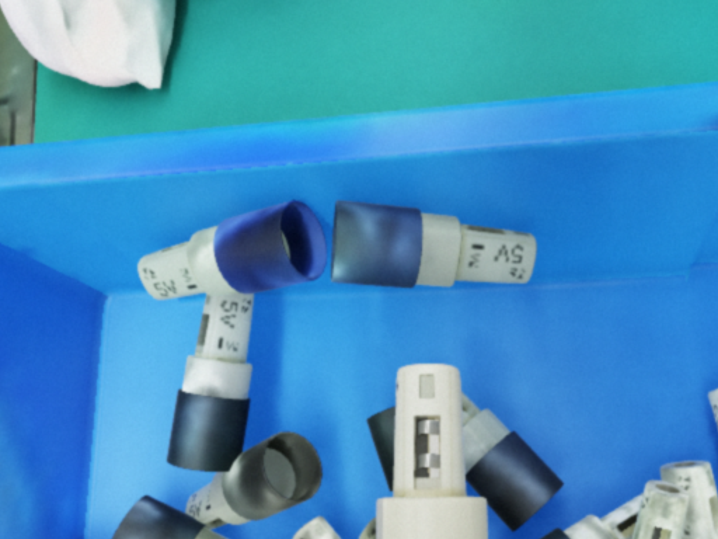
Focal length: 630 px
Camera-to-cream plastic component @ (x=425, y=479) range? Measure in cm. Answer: 10.3
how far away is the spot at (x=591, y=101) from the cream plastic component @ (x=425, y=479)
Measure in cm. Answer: 10.2
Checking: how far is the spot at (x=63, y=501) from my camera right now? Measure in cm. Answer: 22.9
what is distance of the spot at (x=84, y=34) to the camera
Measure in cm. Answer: 28.0
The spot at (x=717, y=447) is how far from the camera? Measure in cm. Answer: 18.6
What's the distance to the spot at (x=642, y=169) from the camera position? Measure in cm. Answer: 15.9
